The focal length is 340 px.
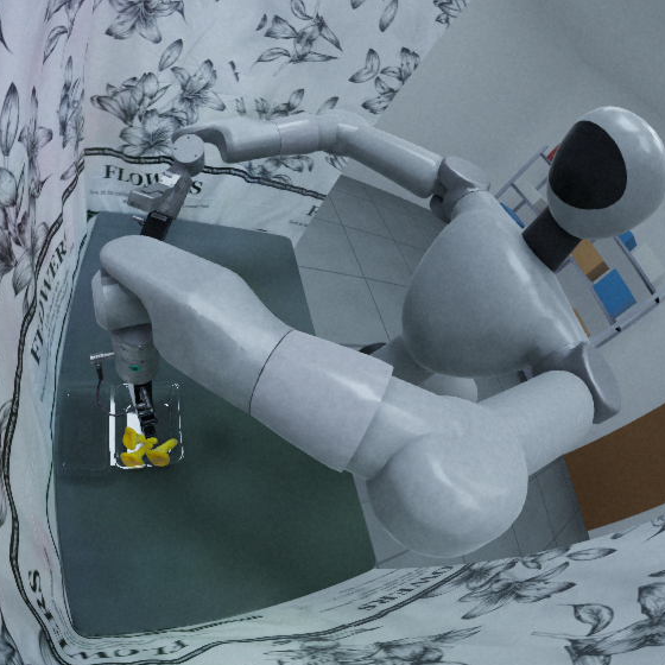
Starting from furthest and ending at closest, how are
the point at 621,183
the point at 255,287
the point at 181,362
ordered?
the point at 255,287, the point at 621,183, the point at 181,362

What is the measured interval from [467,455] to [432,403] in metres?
0.045

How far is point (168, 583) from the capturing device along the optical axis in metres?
0.405

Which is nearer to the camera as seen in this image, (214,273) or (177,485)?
(214,273)

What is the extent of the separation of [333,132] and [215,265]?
1.671 feet

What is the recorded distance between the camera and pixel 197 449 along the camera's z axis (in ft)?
1.886

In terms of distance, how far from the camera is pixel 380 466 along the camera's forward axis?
21.3 centimetres

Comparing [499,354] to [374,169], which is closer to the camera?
[499,354]

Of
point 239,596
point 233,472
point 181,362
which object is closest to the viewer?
point 181,362

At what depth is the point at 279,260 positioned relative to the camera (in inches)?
38.78

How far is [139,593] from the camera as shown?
0.370 metres

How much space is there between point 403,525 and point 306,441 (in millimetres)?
88

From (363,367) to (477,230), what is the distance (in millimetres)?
363

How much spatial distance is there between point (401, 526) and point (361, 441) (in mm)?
66

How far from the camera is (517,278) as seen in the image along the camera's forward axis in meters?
0.416

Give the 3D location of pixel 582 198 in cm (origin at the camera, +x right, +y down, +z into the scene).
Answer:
(30.5, -16.8, 31.4)

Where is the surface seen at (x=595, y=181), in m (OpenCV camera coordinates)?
(0.309, -0.183, 0.288)

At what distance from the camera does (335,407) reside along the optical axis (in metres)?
0.213

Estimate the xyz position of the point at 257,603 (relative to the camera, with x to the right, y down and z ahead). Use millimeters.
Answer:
(-133, 479, 454)

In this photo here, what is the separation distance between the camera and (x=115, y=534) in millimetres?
409

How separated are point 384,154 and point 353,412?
580 millimetres

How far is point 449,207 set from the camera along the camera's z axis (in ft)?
1.918
